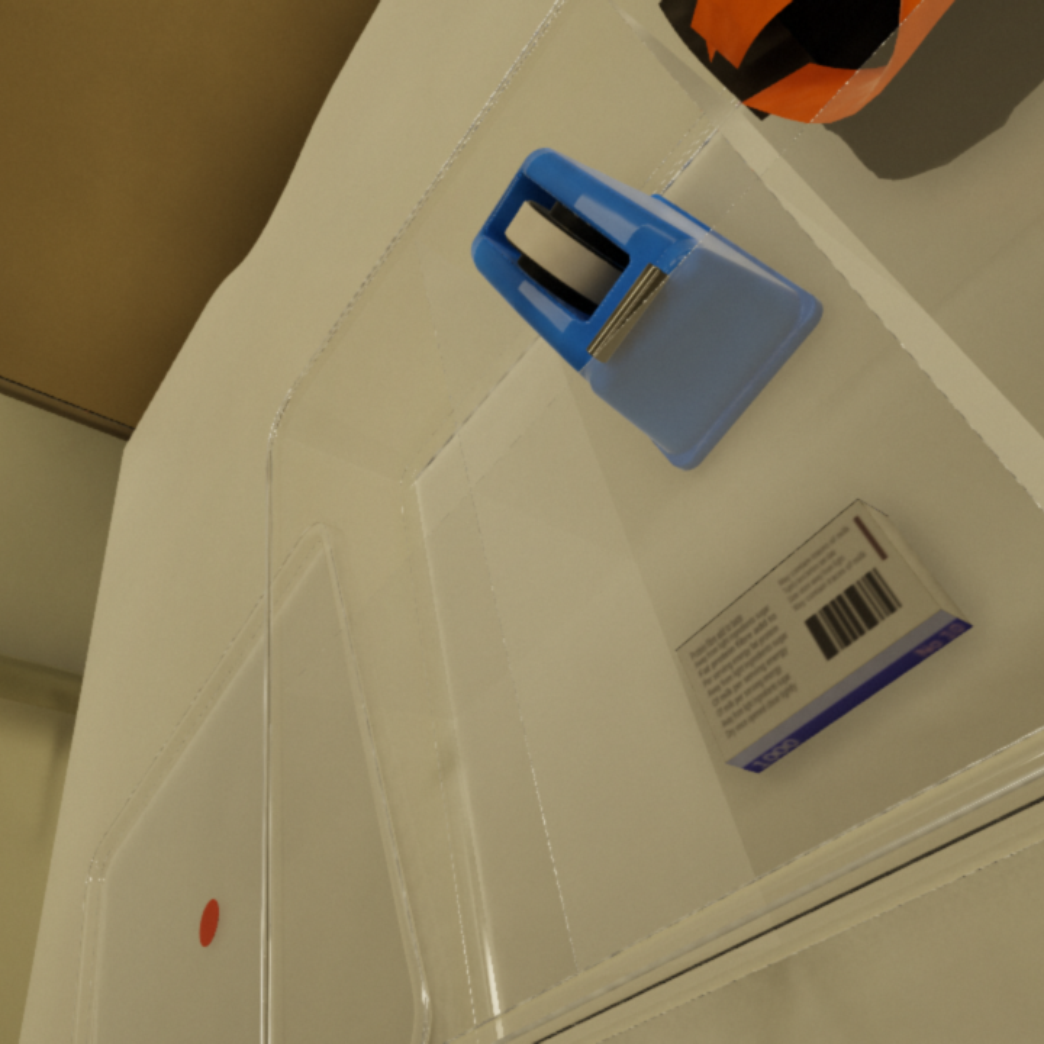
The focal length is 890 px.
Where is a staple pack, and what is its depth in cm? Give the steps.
Position in the image: (809, 634)
Opposite edges: (701, 709), (920, 559)
Size in pixels = √((920 − 701)² + (709 − 559)²) = 265 px
Real size ≈ 5.4 cm
Distance from the camera = focal length × real size ÷ size in pixels = 890 × 5.4 ÷ 265 = 18.1 cm
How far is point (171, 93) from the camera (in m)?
0.763
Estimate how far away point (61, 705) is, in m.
1.580
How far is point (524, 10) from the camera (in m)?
0.449
